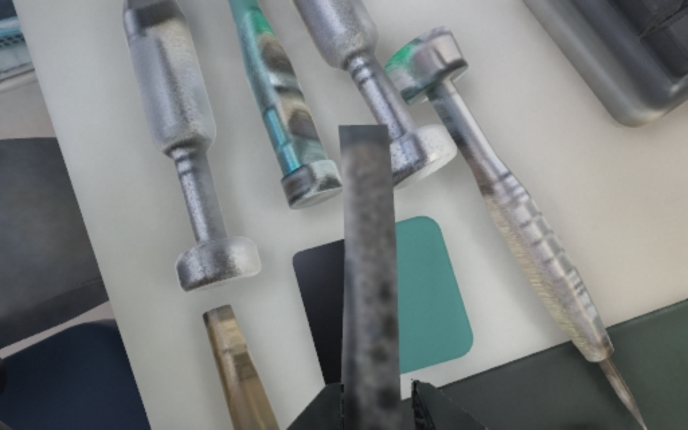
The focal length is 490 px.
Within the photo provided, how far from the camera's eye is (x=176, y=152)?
0.145 meters

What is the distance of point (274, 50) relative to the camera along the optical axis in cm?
15.1

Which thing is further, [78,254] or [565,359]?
[78,254]

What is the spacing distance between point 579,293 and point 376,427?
0.278ft

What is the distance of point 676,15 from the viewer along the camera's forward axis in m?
0.152

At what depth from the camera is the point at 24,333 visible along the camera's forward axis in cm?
22.7

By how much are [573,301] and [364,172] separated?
0.086 m

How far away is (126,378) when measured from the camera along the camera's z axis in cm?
42.6

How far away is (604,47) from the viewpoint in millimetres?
153

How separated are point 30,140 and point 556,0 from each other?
244 mm

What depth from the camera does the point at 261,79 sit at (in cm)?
14.9

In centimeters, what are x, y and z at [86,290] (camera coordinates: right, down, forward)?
(-12.6, 3.7, 24.1)

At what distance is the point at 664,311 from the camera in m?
0.153

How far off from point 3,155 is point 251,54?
0.500 ft

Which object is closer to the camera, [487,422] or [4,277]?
[487,422]

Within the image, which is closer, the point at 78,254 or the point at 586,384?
the point at 586,384

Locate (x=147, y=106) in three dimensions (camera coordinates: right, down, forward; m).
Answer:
(-0.058, -0.032, 0.145)
